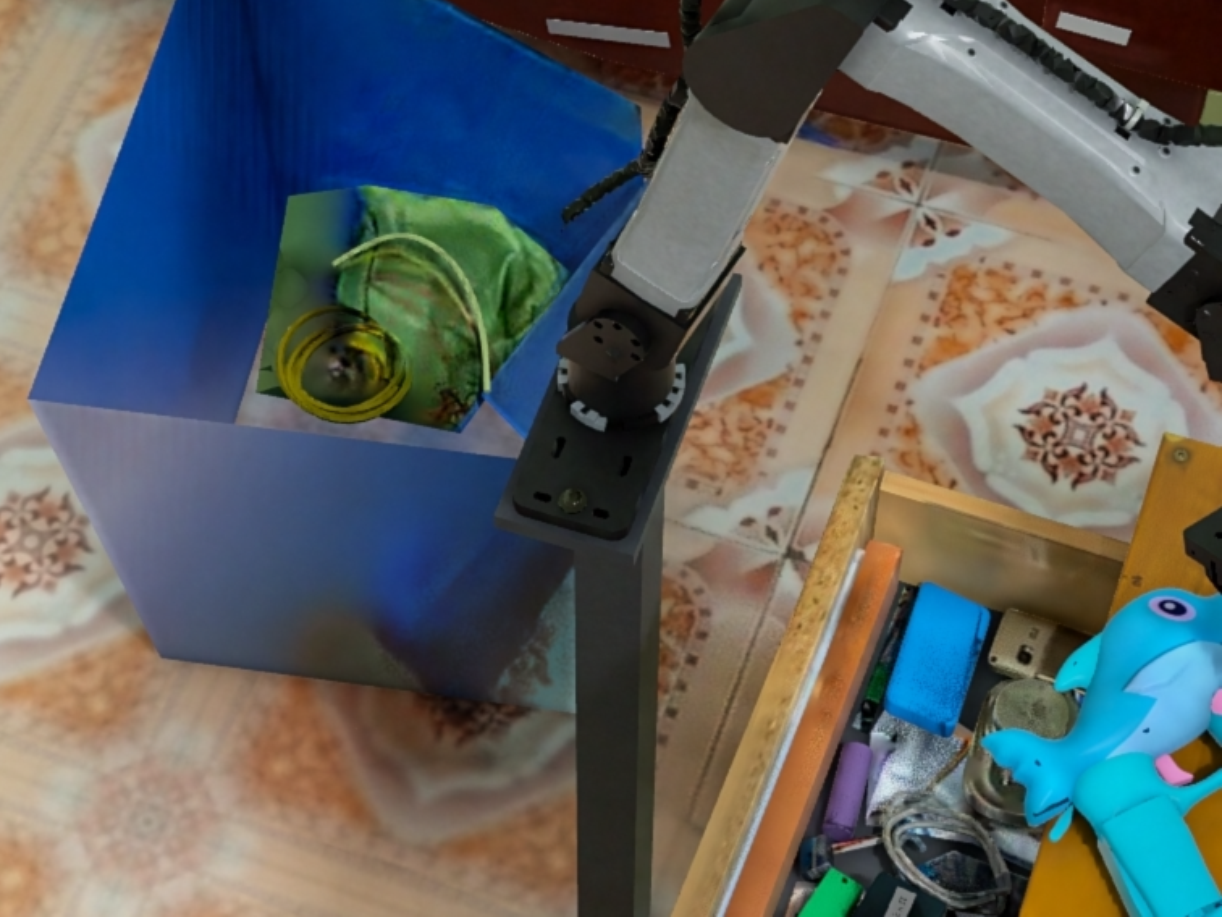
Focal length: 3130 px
distance between the blue power bank at <930, 684> and the purple cylinder at <849, 778> = 8 centimetres.
required jaw opening for the blue power bank = 4 centimetres.
camera-to-blue power bank distance = 184 centimetres.
